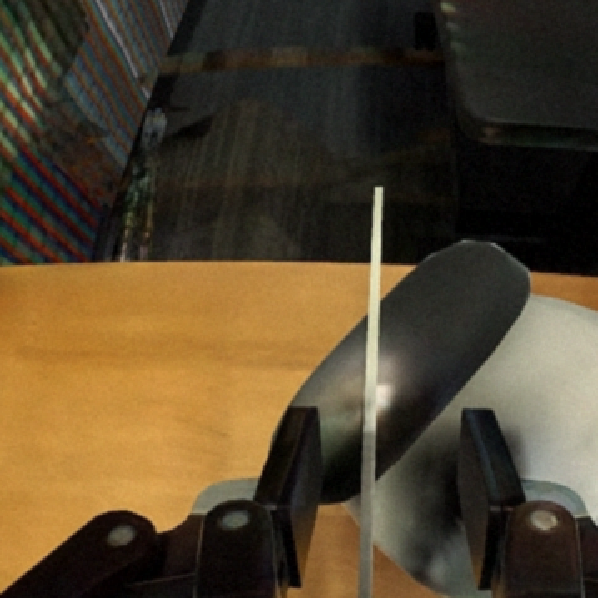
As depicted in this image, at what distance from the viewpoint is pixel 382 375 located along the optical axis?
0.143 metres

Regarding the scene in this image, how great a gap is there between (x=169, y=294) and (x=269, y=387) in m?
0.089

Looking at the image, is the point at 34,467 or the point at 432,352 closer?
the point at 432,352

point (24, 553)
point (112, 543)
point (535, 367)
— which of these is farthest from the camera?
point (24, 553)

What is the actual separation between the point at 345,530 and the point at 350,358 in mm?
149

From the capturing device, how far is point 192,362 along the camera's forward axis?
313 millimetres

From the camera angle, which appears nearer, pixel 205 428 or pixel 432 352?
pixel 432 352

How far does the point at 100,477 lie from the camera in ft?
0.968

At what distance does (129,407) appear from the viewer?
30.9 centimetres

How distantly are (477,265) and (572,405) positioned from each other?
4.8 centimetres

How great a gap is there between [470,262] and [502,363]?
0.031 meters

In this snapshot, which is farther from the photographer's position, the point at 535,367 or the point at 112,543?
the point at 535,367

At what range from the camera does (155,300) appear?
1.093 feet

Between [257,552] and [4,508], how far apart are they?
0.995 feet

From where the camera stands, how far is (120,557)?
2.92 inches

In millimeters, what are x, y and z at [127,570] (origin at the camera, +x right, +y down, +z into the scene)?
(-28, 40, 74)

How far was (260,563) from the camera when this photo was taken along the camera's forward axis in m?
0.071

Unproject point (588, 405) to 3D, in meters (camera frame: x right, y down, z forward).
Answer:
(0.076, 0.027, 0.127)

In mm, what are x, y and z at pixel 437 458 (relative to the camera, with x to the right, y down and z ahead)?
(36, 43, 138)

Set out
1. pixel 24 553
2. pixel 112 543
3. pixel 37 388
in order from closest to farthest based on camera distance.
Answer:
1. pixel 112 543
2. pixel 24 553
3. pixel 37 388

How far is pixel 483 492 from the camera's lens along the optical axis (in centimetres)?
8.9

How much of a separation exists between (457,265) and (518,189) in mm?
862

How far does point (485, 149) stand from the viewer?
96.5 cm
